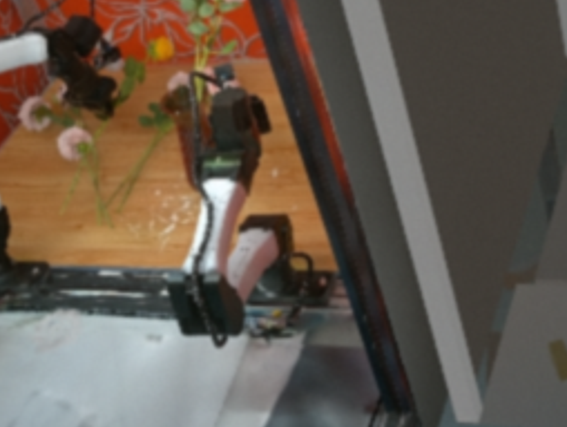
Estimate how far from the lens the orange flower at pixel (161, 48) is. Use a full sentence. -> Looking through the camera, the orange flower at pixel (161, 48) is about 2.89 m away.
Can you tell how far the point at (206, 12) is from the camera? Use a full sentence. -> The camera sees the point at (206, 12) at a depth of 2.54 m.
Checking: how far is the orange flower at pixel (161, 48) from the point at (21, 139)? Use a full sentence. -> A straight line from the orange flower at pixel (161, 48) to the point at (21, 139) would be 0.44 m long.
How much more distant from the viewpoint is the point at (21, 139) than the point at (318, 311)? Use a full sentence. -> Relative to the camera, the point at (21, 139) is deeper than the point at (318, 311) by 0.74 m.
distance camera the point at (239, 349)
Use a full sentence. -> The point at (239, 349) is at a depth of 2.32 m.
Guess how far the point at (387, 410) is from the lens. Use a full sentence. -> The camera is separated from the point at (387, 410) by 2.12 m.
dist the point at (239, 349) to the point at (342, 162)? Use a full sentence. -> The point at (239, 349) and the point at (342, 162) are 0.59 m apart.
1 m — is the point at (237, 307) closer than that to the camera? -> No.
